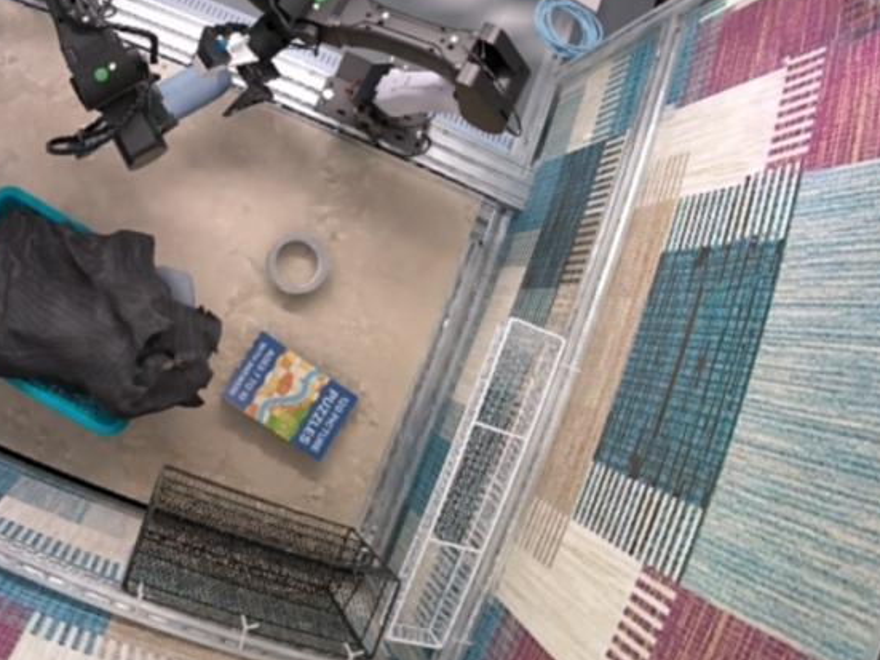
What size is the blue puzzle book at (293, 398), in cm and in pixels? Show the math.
Physical span ≈ 19.5 cm
Opposite edges: (240, 362), (338, 429)
Span in the image = √((338 − 240)² + (429 − 362)²) = 119 px
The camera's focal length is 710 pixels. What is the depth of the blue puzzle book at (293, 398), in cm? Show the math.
Distance from the camera = focal length × physical span / span in the image = 710 × 19.5 / 119 = 116.3 cm
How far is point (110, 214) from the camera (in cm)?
109.1
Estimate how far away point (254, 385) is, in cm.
111.3
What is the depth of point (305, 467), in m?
1.170
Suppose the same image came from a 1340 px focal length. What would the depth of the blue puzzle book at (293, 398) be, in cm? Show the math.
Distance from the camera = focal length × physical span / span in the image = 1340 × 19.5 / 119 = 219.6 cm
